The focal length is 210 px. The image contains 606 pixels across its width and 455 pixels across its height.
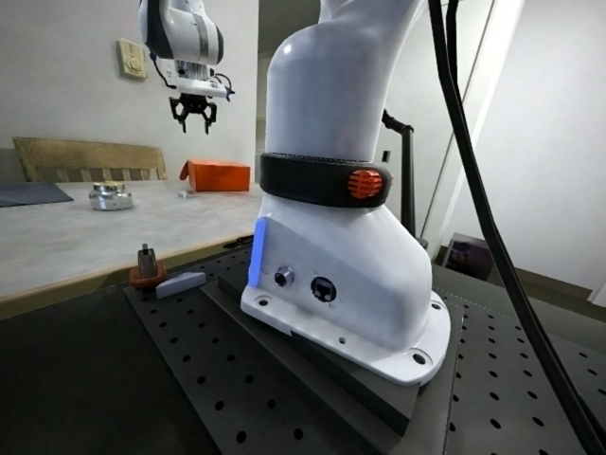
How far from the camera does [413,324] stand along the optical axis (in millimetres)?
162

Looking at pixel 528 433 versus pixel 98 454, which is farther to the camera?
pixel 528 433

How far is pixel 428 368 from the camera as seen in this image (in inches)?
5.96

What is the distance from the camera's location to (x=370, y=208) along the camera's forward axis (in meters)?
0.184

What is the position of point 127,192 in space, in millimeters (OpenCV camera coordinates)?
(-450, -89, 545)

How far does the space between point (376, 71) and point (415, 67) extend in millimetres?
2120

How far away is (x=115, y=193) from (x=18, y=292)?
13.52 inches

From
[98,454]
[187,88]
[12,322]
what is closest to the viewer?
[98,454]

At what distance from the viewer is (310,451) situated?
0.128 metres

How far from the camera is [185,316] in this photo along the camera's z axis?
216 millimetres

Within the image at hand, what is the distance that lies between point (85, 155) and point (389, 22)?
3.686ft

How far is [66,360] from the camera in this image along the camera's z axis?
0.576 feet

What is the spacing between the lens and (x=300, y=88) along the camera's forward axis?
0.520ft

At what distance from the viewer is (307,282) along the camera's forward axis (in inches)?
7.28

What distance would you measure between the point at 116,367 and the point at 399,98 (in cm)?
227.7

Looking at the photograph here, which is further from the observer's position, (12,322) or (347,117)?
(12,322)

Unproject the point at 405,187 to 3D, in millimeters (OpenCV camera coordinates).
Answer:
(236, -92, 488)
